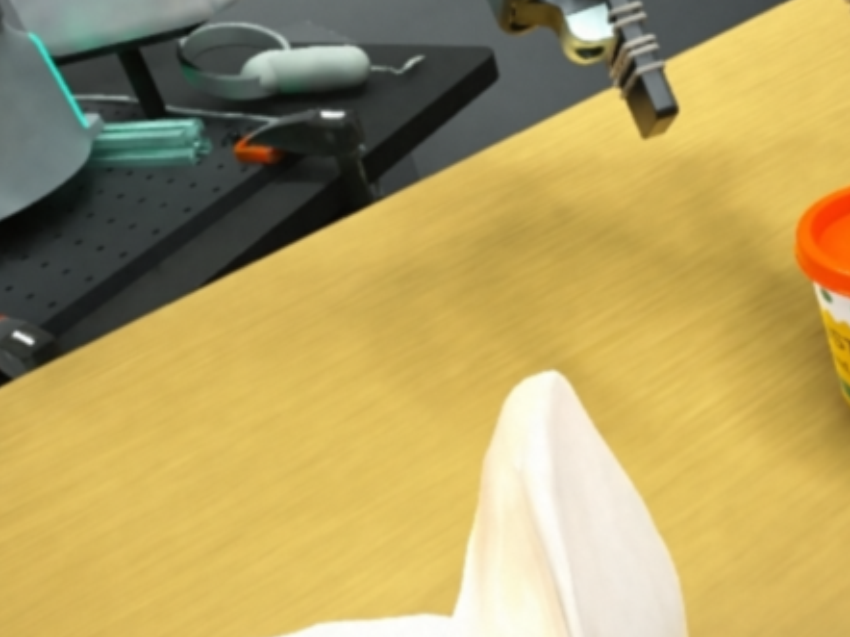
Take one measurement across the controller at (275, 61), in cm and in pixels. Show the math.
Actual size ≈ 19.8 cm
Edges: (179, 61), (421, 61)
Size in the image = 421 − 179 = 242 px
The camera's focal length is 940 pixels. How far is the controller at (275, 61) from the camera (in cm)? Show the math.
Depth = focal length × actual size ÷ size in the image = 940 × 19.8 ÷ 242 = 76.9 cm
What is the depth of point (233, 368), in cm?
38.0
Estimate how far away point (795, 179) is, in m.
0.391
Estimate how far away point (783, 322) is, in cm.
31.4
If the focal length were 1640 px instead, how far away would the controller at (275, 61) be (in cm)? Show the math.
Depth = focal length × actual size ÷ size in the image = 1640 × 19.8 ÷ 242 = 134.2 cm
